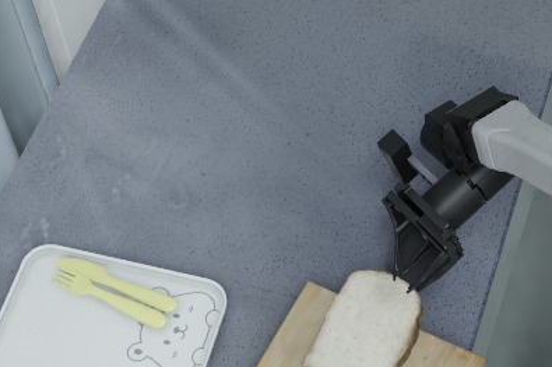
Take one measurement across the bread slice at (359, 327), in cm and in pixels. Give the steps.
Physical size ≈ 10.5 cm
Edge pixels: (326, 313), (410, 350)
Size in pixels = √((410 − 326)² + (350 − 313)²) = 92 px
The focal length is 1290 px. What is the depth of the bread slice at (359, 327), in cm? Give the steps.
Depth = focal length × physical size / size in pixels = 1290 × 10.5 / 92 = 147.2 cm
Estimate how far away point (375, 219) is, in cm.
161.7
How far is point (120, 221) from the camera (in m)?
1.613
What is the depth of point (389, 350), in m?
1.430
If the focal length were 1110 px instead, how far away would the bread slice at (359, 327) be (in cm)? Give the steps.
Depth = focal length × physical size / size in pixels = 1110 × 10.5 / 92 = 126.7 cm
